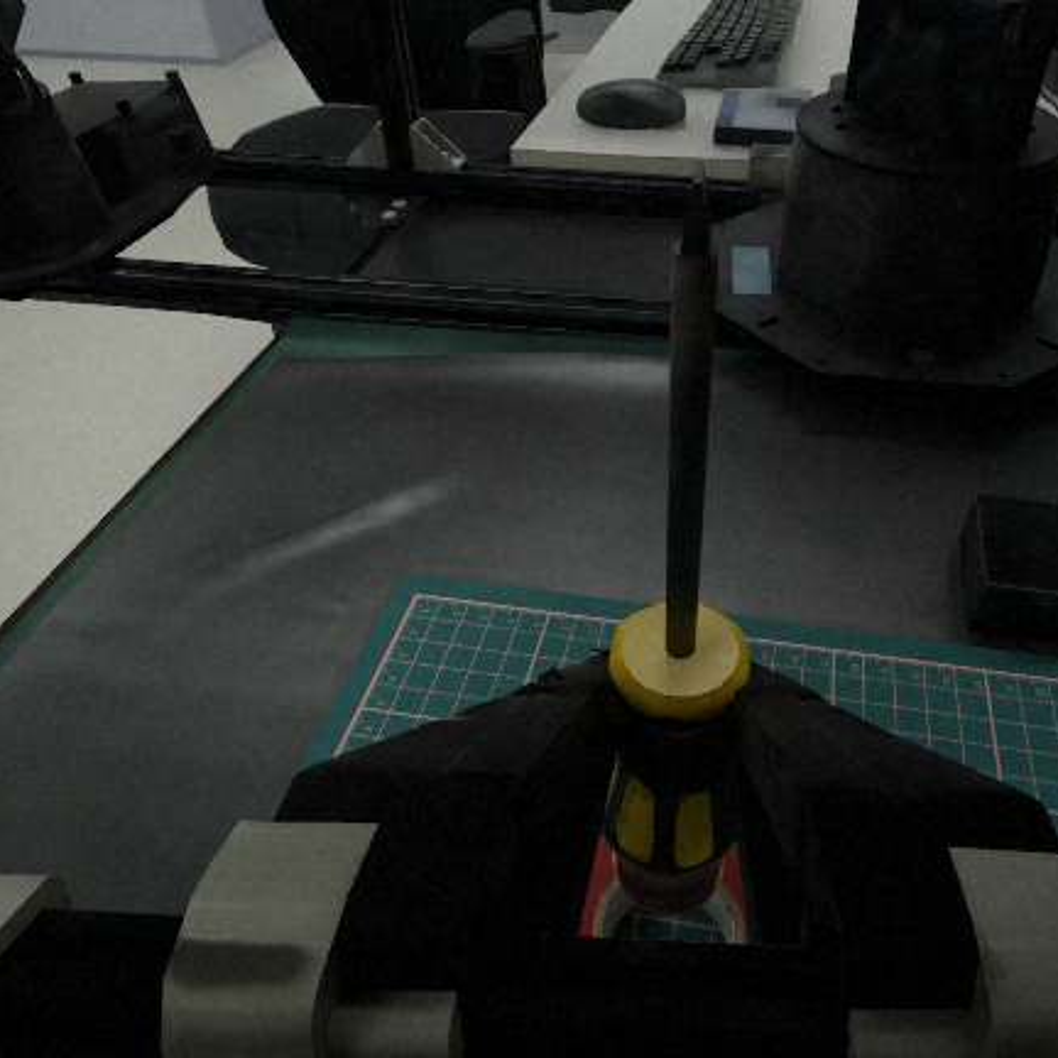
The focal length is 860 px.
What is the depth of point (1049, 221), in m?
0.39
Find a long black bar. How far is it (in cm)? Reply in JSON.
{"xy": [1049, 559], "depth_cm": 29.5}
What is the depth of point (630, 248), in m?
0.54
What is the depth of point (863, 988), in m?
0.07
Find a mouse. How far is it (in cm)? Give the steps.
Pixel: (615, 113)
Endpoints: (575, 104), (685, 104)
Size in the image = 685 - 575 = 110 px
True size ≈ 9.5 cm
Distance from the camera = focal length × true size / size in the image = 860 × 9.5 / 110 = 74.3 cm
